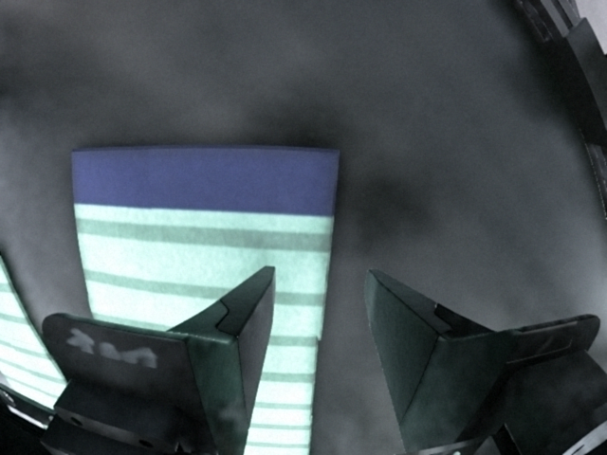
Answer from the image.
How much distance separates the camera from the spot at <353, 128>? 10.5 cm
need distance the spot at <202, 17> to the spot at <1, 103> 12.7 cm
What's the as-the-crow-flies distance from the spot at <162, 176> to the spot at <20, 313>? 16.2 cm
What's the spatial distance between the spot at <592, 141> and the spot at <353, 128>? 13.0 cm
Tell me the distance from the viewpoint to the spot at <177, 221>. 11.2 cm
